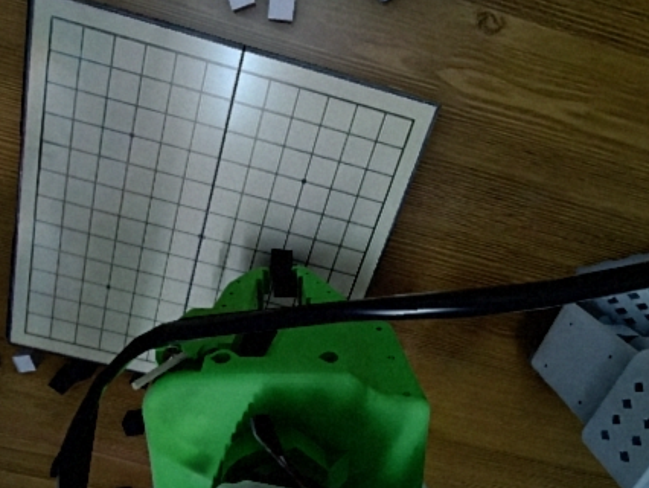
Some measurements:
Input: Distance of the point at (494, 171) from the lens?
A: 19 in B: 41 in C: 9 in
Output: C: 9 in
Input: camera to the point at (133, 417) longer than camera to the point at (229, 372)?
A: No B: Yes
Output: B: Yes
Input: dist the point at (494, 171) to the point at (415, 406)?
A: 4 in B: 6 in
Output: B: 6 in
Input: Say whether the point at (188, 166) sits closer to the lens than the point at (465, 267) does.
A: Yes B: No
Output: A: Yes
